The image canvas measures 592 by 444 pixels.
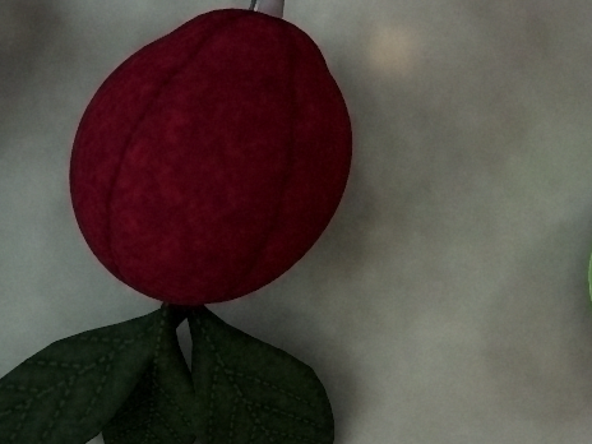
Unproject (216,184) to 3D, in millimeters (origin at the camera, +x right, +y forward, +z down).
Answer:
(-16, 116, -8)

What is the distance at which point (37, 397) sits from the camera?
0.169 metres

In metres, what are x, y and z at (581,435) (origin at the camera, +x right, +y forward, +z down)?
(0.115, 0.235, 0.087)

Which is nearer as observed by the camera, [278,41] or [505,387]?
[278,41]

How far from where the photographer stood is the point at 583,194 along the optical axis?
20.6cm

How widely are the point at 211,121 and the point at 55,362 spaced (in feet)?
0.331

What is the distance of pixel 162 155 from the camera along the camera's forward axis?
0.375ft

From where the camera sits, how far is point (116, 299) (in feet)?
0.665

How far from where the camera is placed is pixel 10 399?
16.8 cm

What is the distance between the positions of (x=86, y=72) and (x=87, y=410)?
0.347 ft

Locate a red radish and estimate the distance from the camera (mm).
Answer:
(220, 93), 118 mm

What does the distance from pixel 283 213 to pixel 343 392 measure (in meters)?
0.118

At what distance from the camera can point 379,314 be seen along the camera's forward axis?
213mm

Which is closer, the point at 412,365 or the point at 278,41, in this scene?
the point at 278,41

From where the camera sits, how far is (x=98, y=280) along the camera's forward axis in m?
0.200

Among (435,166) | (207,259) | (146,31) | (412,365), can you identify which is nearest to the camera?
(207,259)

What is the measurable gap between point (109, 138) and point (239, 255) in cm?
3.7

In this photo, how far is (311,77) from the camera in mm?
132
